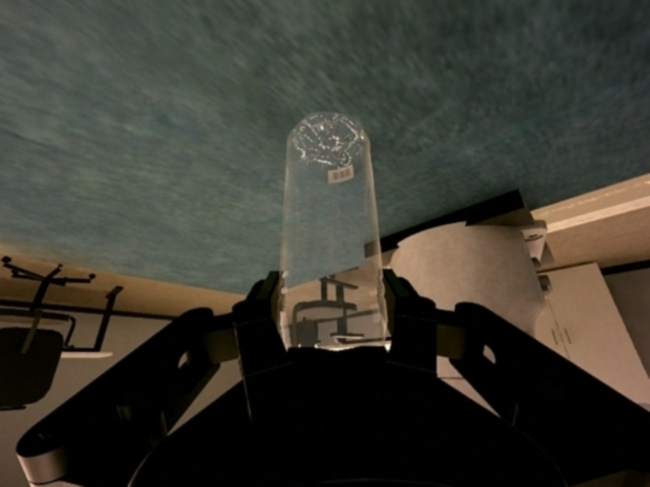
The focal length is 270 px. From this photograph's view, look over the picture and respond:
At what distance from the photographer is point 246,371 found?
2.66 inches

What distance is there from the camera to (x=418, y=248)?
0.951ft

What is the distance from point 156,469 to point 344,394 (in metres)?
0.040

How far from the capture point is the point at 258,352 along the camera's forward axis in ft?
0.244

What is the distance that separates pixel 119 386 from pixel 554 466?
9.8 centimetres

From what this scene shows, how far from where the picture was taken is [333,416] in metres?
0.062

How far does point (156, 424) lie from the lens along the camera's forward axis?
6.8cm

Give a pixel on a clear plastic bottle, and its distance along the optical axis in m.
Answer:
(340,254), 0.124 m

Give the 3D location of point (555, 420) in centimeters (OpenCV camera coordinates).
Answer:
(5.6, 4.3, 6.7)

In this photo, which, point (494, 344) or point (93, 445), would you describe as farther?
point (494, 344)

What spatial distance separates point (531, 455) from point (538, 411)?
0.068 feet

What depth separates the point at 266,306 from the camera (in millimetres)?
118

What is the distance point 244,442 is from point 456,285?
250 mm

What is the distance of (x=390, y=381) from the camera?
60 millimetres

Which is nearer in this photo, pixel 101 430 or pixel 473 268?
pixel 101 430

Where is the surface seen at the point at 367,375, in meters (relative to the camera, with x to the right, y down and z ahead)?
(0.011, 0.036, 0.074)

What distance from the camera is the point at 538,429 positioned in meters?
0.065

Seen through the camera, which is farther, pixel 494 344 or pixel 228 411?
pixel 494 344
